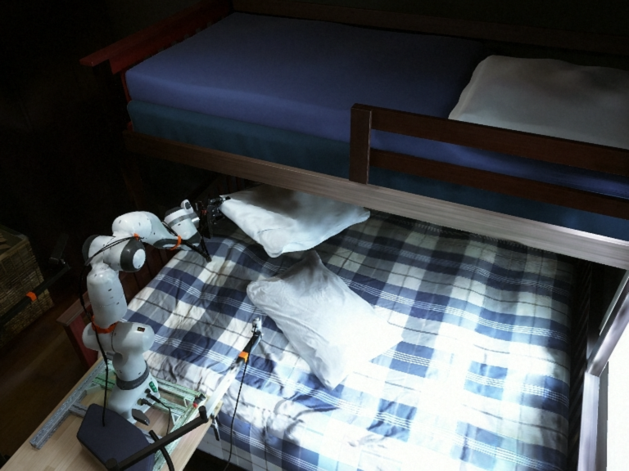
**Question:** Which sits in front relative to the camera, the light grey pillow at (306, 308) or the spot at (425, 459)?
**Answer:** The spot at (425, 459).

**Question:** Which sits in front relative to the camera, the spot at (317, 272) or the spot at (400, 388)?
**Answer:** The spot at (400, 388).

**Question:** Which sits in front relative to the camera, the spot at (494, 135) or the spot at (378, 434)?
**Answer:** The spot at (494, 135).

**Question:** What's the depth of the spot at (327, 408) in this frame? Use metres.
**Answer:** Roughly 2.12 metres.

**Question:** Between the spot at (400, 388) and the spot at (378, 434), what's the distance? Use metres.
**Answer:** Roughly 0.23 metres.

